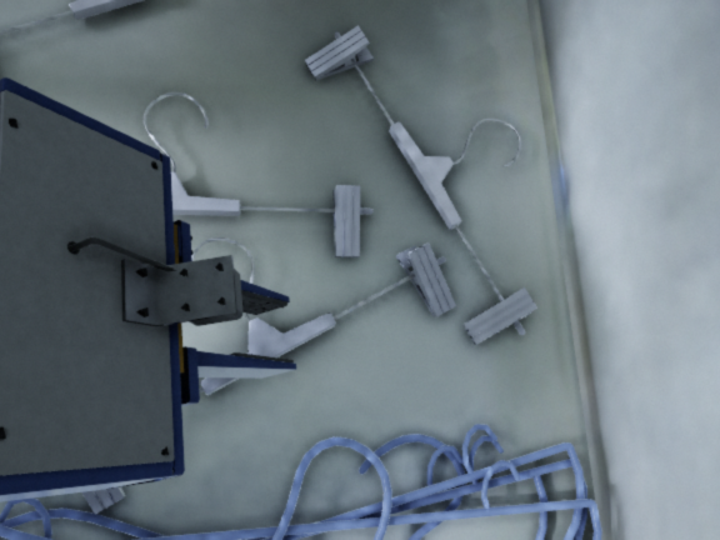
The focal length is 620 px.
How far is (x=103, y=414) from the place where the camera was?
242 mm

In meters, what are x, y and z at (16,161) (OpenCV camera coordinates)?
(-0.128, -0.041, 0.241)

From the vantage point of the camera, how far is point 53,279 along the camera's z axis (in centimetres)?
24.0

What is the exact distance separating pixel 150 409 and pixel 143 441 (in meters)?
0.014

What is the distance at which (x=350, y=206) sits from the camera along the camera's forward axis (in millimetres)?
458

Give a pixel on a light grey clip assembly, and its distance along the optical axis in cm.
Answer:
(425,276), 45.0 cm

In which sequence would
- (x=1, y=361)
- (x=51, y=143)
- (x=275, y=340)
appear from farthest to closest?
(x=275, y=340) → (x=51, y=143) → (x=1, y=361)

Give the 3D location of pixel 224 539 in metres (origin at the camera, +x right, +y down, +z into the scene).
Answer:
(-0.080, 0.159, 0.371)

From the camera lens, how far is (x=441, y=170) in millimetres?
485

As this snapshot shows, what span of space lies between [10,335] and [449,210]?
0.324 metres

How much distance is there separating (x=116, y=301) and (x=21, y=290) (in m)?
0.040

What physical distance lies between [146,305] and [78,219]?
45mm

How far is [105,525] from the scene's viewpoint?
1.258 feet

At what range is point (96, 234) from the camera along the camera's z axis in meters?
0.263

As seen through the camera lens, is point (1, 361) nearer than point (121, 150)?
Yes

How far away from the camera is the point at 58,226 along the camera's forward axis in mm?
249

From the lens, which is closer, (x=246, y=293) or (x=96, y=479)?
(x=96, y=479)

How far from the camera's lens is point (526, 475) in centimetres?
41.4

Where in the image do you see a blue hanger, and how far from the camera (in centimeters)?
(138, 531), 38.4 centimeters
